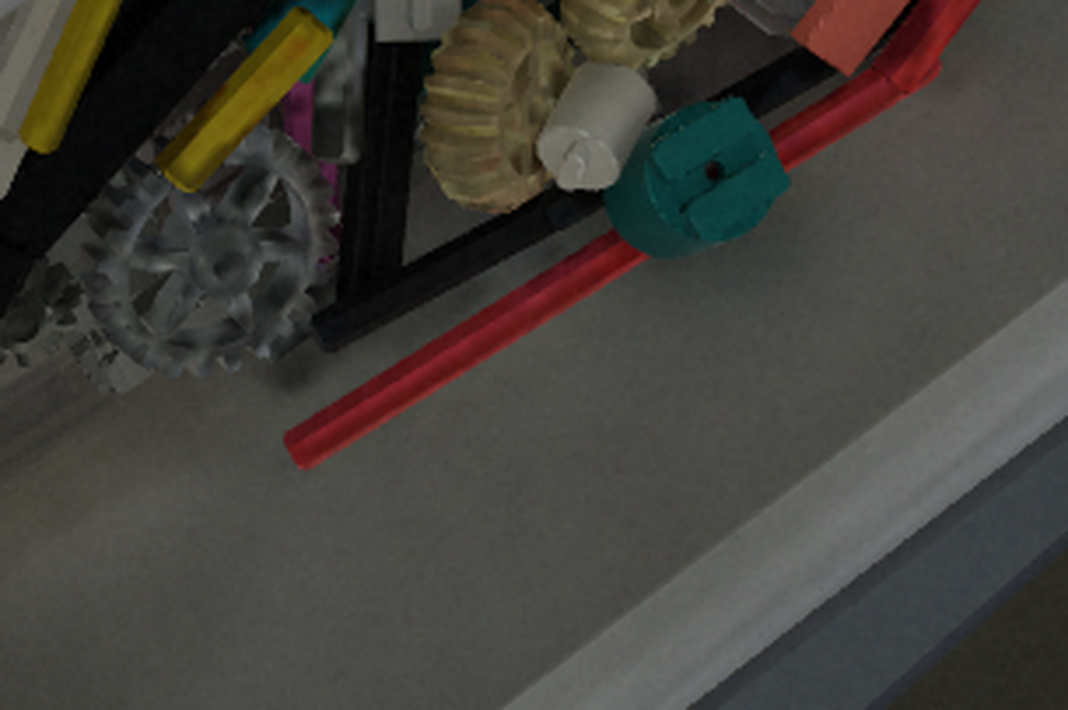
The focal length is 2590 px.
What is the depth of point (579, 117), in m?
0.259
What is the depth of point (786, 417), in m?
0.249
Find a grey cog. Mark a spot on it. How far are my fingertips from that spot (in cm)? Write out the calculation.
Where the fingertips would meet: pixel (664, 163), depth ≈ 10.0 cm
Grey cog: pixel (215, 246), depth ≈ 26.3 cm
Ahead = object depth - fingertip depth = 26.3 - 10.0 = 16.3 cm
Right of the fingertips ≈ -2.7 cm
Down from the fingertips ≈ 1.6 cm
Distance = √(ahead² + right² + down²) = √(16.3² + (-2.7)² + 1.6²) = 16.6 cm
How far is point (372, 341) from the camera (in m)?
0.277
